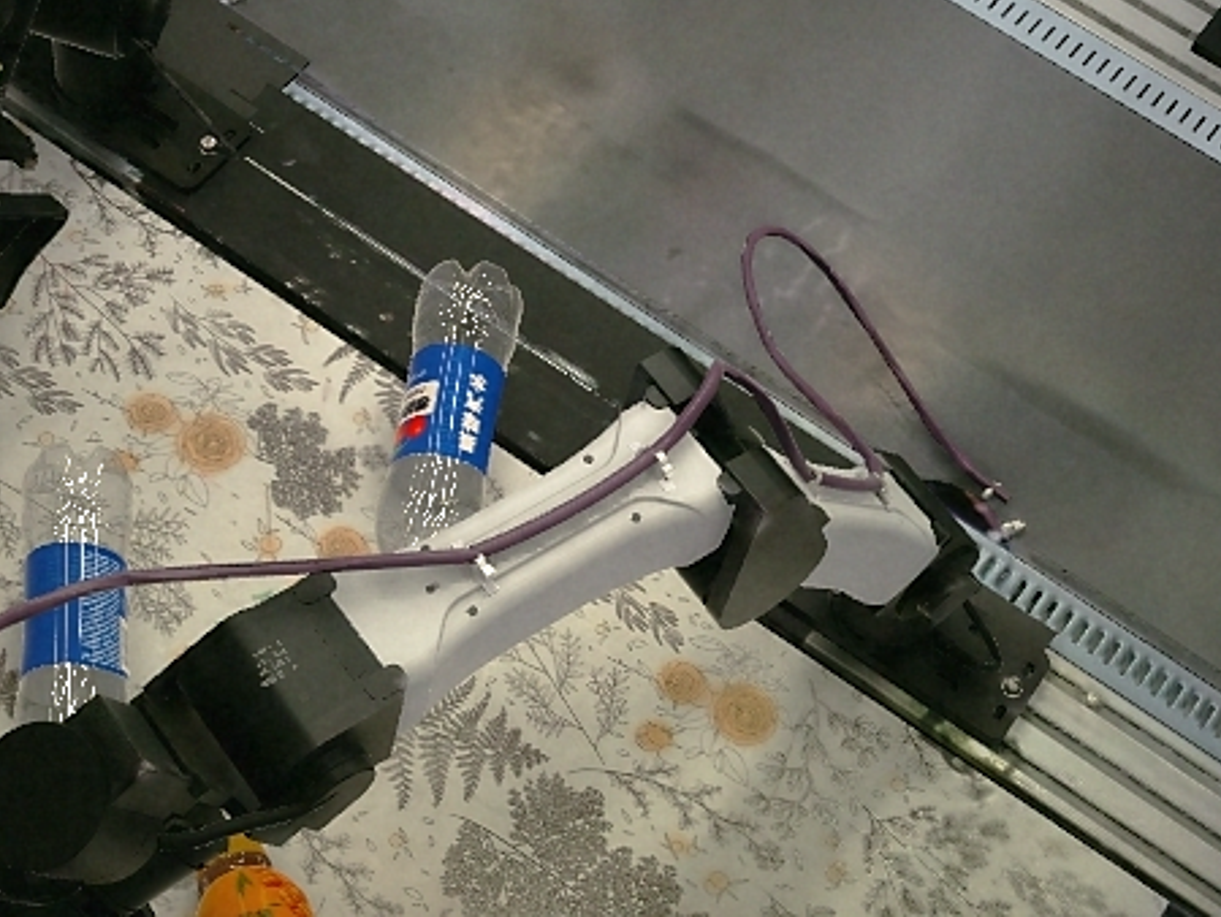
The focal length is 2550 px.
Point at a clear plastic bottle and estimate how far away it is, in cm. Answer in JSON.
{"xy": [457, 340], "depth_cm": 152.6}
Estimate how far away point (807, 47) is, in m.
1.746
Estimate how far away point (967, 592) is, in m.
1.416
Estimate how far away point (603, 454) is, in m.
1.096
